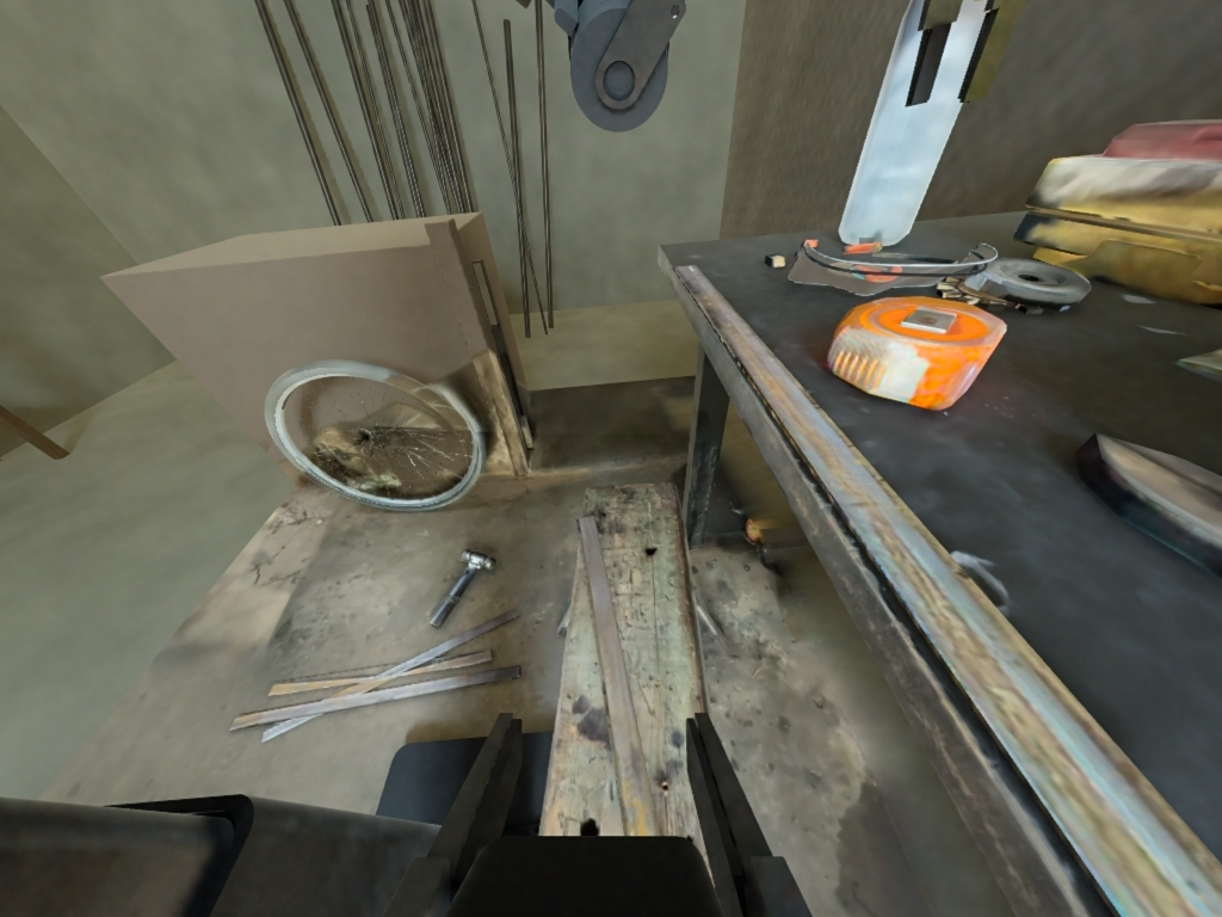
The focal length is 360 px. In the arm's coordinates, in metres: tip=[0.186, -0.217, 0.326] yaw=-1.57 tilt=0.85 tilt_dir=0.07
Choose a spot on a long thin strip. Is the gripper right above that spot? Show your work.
Long thin strip: pixel (633, 768)
Going straight down, the gripper lands at: (633, 816)
Gap right in the image ≈ 0.000 m
Gap up in the image ≈ 0.034 m
Image right, in the arm's axes = (cos(yaw), sin(yaw)) = (cos(-1.57), sin(-1.57)) = (0.001, -1.000)
Image up, in the arm's axes = (-sin(yaw), cos(yaw)) = (1.000, 0.001)
Move = gap right × image right + gap up × image up = 0.000 × (0.001, -1.000) + 0.034 × (1.000, 0.001) = (0.034, 0.000) m
Goal = tip + move = (0.186, -0.217) + (0.034, 0.000) = (0.220, -0.217) m
Length of the move = √(0.034² + 0.000²) = 0.034 m
Lined up (within 0.02 m)? 0.034 ≥ 0.02, so no
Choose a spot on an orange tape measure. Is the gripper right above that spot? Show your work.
Orange tape measure: pixel (927, 368)
Going straight down, the gripper lands at: (633, 816)
Gap right in the image ≈ 0.192 m
Gap up in the image ≈ 0.172 m
Image right, in the arm's axes = (cos(yaw), sin(yaw)) = (cos(-1.57), sin(-1.57)) = (0.001, -1.000)
Image up, in the arm's axes = (-sin(yaw), cos(yaw)) = (1.000, 0.001)
Move = gap right × image right + gap up × image up = 0.192 × (0.001, -1.000) + 0.172 × (1.000, 0.001) = (0.172, -0.192) m
Goal = tip + move = (0.186, -0.217) + (0.172, -0.192) = (0.358, -0.409) m
Length of the move = √(0.172² + (-0.192)²) = 0.258 m
Lined up (within 0.02 m)? 0.258 ≥ 0.02, so no
